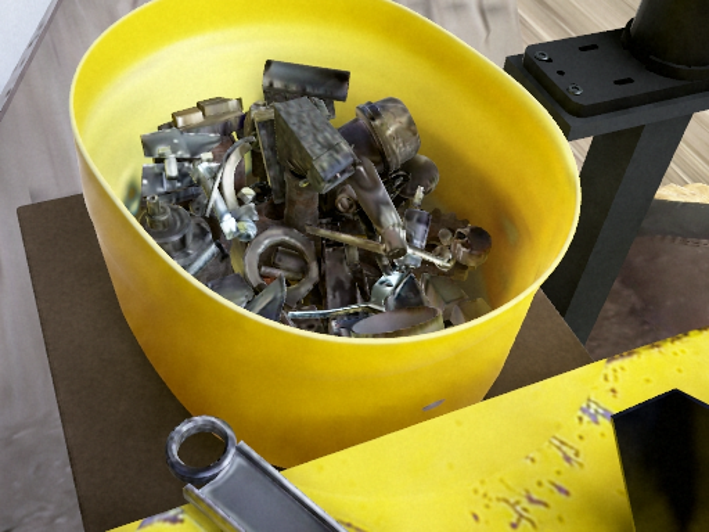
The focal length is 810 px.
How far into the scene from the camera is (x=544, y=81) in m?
0.520

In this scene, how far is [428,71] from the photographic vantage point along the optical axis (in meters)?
0.502

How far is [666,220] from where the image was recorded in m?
0.983

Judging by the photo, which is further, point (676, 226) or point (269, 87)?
point (676, 226)

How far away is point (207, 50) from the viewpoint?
1.666ft

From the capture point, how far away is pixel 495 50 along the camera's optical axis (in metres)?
1.524

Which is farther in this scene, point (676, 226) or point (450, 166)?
point (676, 226)

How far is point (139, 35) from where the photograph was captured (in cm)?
47.3

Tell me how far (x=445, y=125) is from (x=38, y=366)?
67.0 centimetres

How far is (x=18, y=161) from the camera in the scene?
47.97 inches

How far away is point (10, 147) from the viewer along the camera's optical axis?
1.238m

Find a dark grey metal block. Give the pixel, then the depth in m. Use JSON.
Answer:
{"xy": [312, 137], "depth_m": 0.449}

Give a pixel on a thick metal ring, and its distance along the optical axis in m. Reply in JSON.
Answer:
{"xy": [306, 251], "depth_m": 0.480}

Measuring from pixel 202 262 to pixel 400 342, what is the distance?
16.5cm

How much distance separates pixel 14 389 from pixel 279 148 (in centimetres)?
63.9

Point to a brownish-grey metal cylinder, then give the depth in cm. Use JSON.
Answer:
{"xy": [380, 146], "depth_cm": 47.9}

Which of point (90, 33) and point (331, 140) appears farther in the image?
point (90, 33)

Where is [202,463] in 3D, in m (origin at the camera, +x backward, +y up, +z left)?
(-0.449, -0.109, 0.084)

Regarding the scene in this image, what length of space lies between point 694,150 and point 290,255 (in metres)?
1.489

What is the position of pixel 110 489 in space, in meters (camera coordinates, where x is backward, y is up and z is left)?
(-0.434, -0.120, 0.131)
